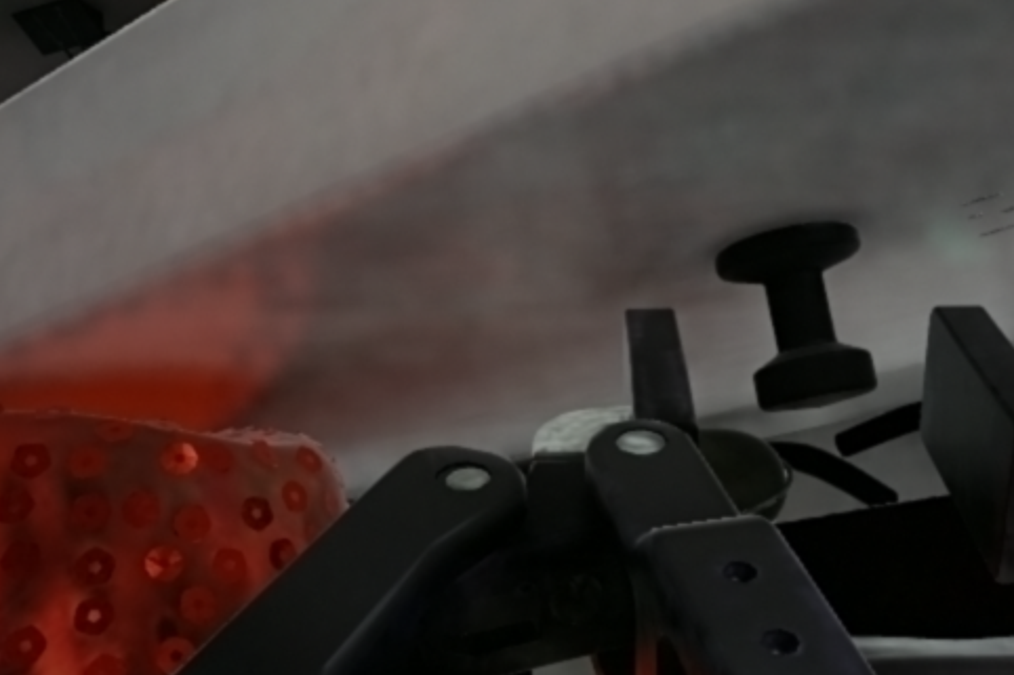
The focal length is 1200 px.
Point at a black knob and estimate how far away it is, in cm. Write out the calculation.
Position in the image: (785, 257)
Edge pixels: (784, 227), (806, 407)
Size in pixels = √((806 − 784)² + (407 − 227)²) = 181 px
Physical size ≈ 2.3 cm
Distance from the camera = focal length × physical size ÷ size in pixels = 1200 × 2.3 ÷ 181 = 15.2 cm
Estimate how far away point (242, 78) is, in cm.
12.2
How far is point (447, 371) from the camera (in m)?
0.222
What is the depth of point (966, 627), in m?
0.334
